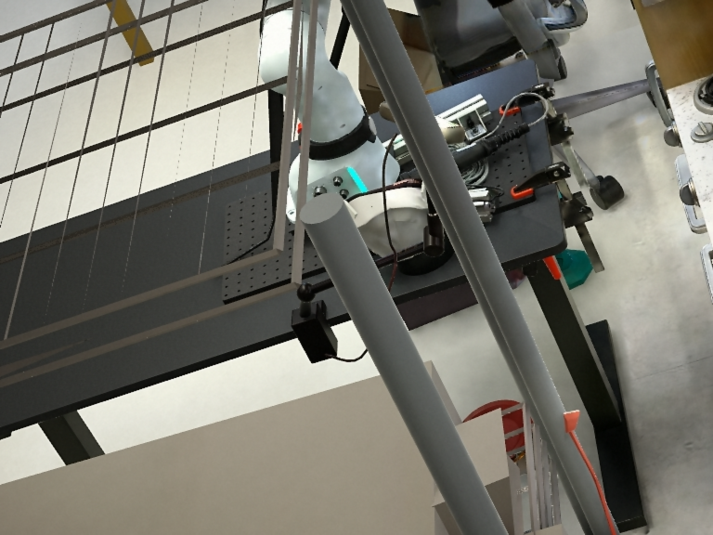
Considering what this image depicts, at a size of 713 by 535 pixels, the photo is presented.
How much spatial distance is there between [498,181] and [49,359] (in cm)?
89.6

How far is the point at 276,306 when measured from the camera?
3.531 metres

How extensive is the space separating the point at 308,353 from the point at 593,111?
1.678 m

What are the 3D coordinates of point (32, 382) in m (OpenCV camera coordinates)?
(-0.597, 0.211, 3.644)

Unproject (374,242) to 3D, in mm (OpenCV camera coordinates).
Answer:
(31, -42, 3380)

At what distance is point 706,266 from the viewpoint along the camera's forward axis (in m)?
3.587

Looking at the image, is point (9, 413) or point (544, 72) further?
point (544, 72)

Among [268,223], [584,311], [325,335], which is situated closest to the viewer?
[325,335]

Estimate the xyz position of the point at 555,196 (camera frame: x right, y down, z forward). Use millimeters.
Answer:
(348, -124, 3459)

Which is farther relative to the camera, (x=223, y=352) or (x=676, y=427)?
(x=676, y=427)

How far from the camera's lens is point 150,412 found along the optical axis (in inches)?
182.73

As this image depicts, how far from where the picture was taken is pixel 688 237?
437.2 centimetres

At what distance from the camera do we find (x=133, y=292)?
147.30 inches

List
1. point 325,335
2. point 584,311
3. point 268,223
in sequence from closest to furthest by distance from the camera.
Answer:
point 325,335, point 268,223, point 584,311

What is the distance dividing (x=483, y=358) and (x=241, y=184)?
2.504 feet

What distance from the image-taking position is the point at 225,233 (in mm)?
3748

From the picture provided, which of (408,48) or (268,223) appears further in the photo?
(408,48)

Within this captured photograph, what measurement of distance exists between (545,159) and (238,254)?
59.2 centimetres

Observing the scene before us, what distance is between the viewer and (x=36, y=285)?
12.762 feet

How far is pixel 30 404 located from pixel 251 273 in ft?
1.528

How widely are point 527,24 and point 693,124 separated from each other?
0.704m

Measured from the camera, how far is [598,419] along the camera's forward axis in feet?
12.924

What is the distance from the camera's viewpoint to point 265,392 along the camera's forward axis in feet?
14.871
